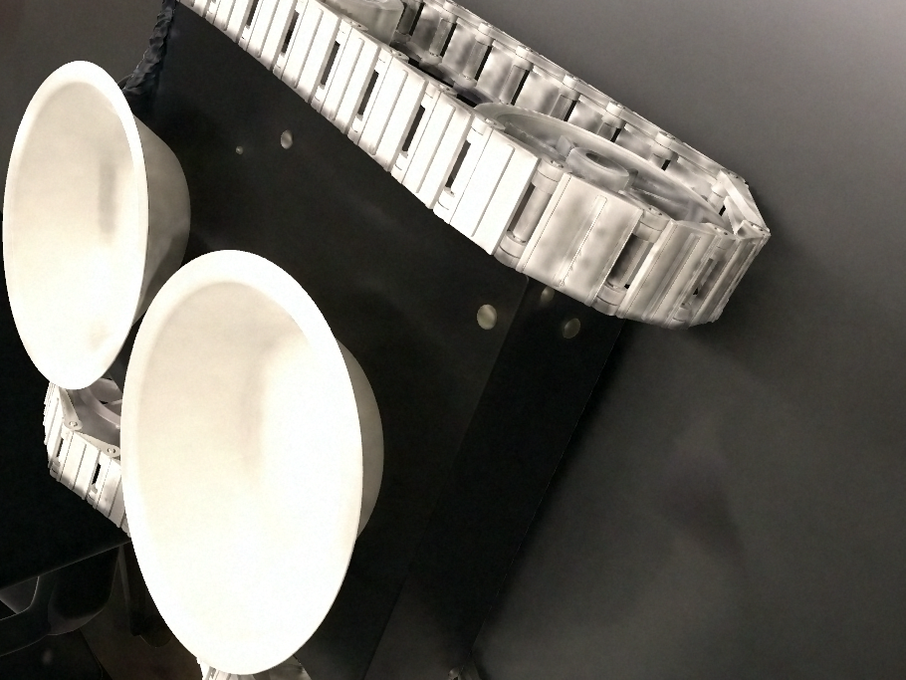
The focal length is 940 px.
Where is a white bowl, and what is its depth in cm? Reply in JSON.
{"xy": [209, 371], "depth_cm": 30.9}
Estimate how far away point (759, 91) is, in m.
0.264
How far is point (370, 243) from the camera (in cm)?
28.6
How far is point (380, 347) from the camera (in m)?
0.283
